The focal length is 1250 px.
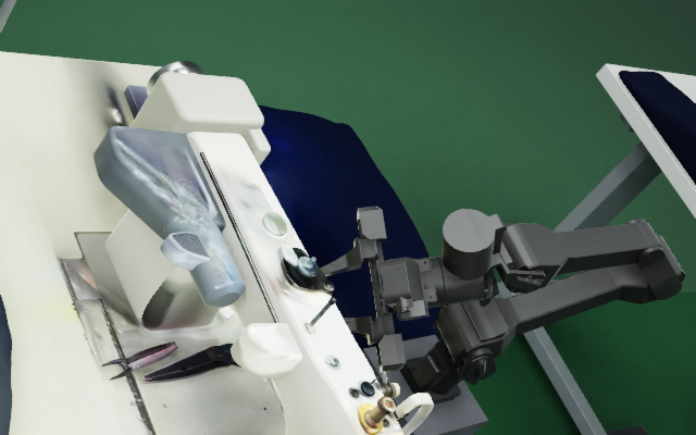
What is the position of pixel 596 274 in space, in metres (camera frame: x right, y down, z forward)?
(0.315, 0.072, 1.584)

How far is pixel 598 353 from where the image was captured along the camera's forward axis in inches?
125.15

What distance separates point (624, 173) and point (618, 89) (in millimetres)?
275

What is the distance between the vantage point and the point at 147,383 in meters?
1.384

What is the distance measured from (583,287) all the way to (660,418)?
66.69 inches

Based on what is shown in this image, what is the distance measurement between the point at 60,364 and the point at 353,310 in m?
0.678

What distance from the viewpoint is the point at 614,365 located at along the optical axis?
318.3 centimetres

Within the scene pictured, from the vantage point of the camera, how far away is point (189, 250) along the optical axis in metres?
1.282

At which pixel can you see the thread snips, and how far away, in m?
(132, 364), 1.380 m

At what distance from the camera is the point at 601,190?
2838 millimetres

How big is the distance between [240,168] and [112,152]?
5.69 inches

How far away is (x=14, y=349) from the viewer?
1.321 meters

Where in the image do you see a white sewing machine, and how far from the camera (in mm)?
(191,258), 1282 mm

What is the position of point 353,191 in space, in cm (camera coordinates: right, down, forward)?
(1.0, -4.4, 213.5)

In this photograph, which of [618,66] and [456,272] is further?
[618,66]

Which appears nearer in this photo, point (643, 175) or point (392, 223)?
point (392, 223)

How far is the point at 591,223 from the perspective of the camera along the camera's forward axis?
2.909 m

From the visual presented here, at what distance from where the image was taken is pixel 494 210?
3356 mm

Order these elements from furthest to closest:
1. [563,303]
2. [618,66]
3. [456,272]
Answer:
1. [618,66]
2. [563,303]
3. [456,272]
